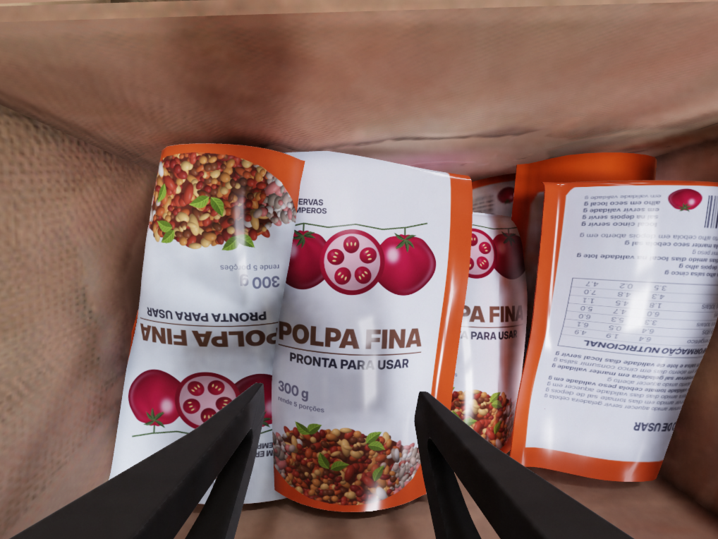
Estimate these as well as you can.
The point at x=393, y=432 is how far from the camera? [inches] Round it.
5
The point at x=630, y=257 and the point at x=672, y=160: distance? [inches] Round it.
4
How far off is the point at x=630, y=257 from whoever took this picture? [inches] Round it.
6
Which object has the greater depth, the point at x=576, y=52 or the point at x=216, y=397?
point at x=216, y=397
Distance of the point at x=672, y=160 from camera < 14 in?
Yep.
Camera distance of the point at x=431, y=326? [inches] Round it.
6
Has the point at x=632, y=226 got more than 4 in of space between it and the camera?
Yep.
